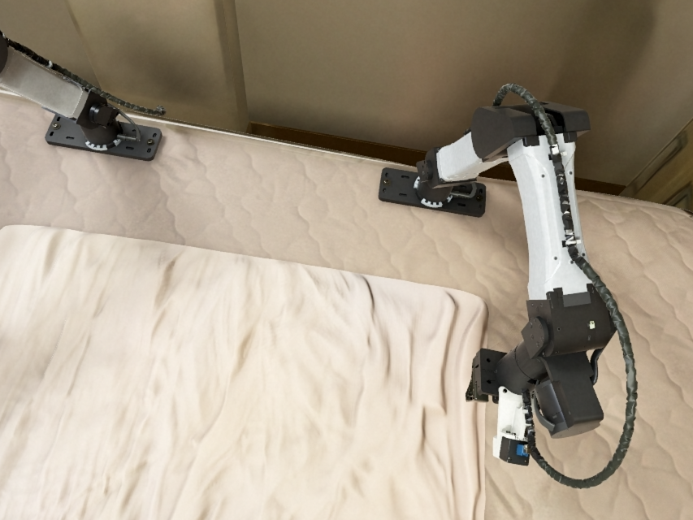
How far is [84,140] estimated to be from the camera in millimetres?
1083

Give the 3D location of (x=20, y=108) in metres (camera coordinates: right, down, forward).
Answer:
(-0.621, -0.289, 1.127)

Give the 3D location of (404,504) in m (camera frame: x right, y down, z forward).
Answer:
(0.085, 0.355, 0.856)

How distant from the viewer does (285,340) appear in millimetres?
940

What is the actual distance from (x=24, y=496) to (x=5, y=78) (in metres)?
0.57

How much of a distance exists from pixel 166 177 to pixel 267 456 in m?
0.53

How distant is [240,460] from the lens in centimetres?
86.4

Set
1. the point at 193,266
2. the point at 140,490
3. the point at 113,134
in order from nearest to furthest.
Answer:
the point at 140,490 → the point at 193,266 → the point at 113,134

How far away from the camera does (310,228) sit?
105.6 cm

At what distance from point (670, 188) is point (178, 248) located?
1.26 meters

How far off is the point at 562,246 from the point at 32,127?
972 millimetres

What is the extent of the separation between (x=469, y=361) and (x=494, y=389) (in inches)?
6.90

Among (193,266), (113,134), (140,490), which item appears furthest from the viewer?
(113,134)

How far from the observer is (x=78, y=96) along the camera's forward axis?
93.3cm

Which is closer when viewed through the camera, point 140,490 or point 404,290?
point 140,490

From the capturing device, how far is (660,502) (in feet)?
2.95

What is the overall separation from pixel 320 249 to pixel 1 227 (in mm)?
545

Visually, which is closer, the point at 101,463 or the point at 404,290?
the point at 101,463

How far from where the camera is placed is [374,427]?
88.9 cm

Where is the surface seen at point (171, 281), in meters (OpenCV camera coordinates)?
(-0.292, 0.036, 0.981)

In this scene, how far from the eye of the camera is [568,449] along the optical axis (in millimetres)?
922

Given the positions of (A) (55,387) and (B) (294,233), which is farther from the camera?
(B) (294,233)

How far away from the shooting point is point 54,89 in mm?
886
